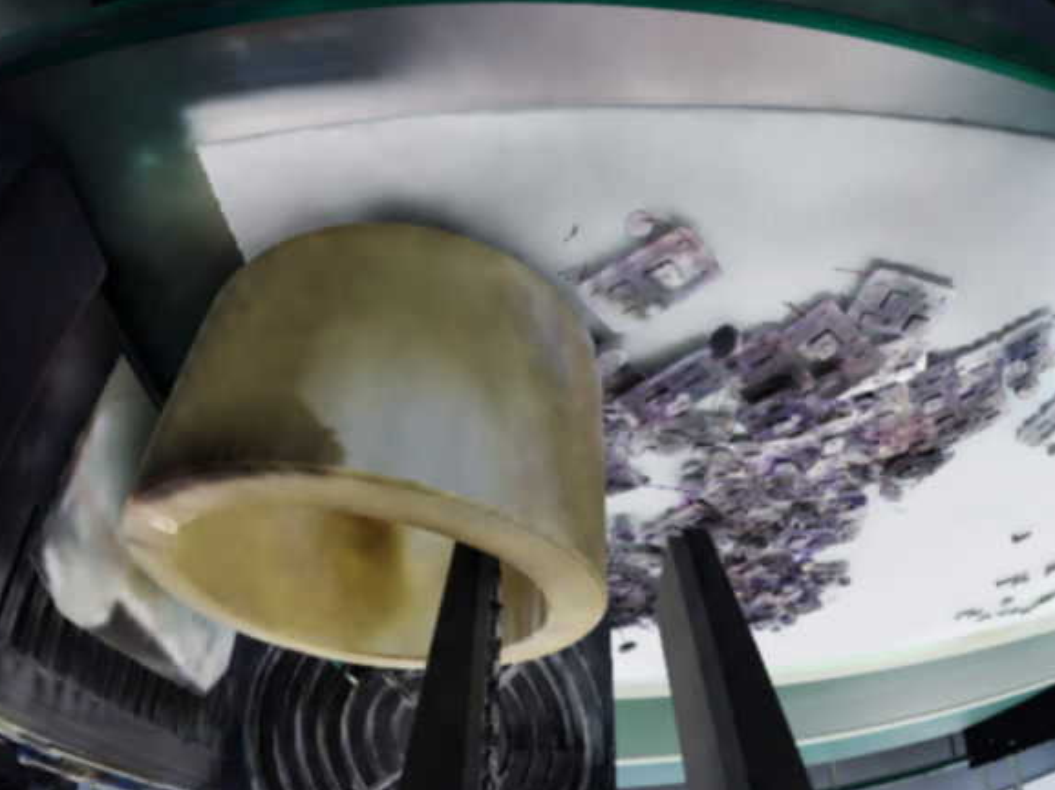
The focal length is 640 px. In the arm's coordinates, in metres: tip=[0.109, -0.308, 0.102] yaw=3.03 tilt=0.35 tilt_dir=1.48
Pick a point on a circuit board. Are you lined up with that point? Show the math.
Circuit board: at (887, 298)
Going straight down, the gripper lands at: (572, 404)
Error right in the image ≈ 0.064 m
Error up in the image ≈ 0.033 m
Image right, in the arm's axes = (cos(yaw), sin(yaw)) = (cos(3.03), sin(3.03)) = (-0.994, 0.111)
Image up, in the arm's axes = (-sin(yaw), cos(yaw)) = (-0.111, -0.994)
Move = error right × image right + error up × image up = 0.064 × (-0.994, 0.111) + 0.033 × (-0.111, -0.994) = (-0.067, -0.026) m
Goal = tip + move = (0.109, -0.308) + (-0.067, -0.026) = (0.042, -0.334) m
Distance to move = √((-0.067)² + (-0.026)²) = 0.072 m
Lined up (within 0.02 m)? 0.072 ≥ 0.02, so no
